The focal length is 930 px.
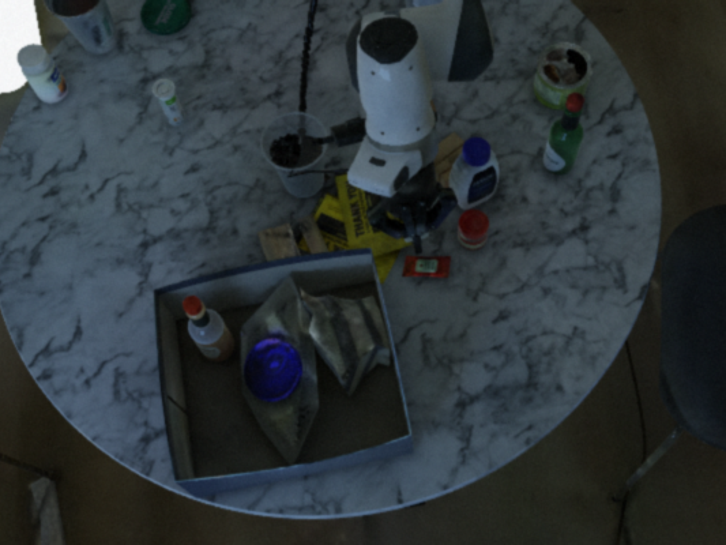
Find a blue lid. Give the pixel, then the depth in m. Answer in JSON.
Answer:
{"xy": [282, 368], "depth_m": 1.267}

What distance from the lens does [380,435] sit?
1283mm

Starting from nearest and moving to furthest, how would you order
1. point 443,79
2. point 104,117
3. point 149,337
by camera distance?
point 443,79 < point 149,337 < point 104,117

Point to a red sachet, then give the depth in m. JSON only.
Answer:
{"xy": [410, 266], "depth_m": 1.377}

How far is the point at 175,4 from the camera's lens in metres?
1.590

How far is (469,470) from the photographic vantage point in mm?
1260

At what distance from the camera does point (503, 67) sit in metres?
1.509

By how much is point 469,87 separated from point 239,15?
0.415 m

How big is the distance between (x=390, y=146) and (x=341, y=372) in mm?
306

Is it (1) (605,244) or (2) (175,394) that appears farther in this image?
(1) (605,244)

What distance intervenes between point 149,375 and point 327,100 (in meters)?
0.522

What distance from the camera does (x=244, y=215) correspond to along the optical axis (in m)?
1.431

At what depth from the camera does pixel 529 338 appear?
52.27 inches

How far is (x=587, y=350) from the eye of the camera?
4.316 ft

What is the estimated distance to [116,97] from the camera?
153.0cm

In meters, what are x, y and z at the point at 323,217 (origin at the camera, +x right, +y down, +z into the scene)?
(-0.060, -0.084, 1.419)

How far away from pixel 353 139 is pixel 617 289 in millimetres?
449

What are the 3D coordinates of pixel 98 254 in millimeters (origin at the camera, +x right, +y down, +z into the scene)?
(-403, -28, 1420)

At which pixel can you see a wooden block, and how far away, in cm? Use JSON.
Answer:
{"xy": [308, 221], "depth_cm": 140.2}

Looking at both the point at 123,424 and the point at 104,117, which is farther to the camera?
the point at 104,117
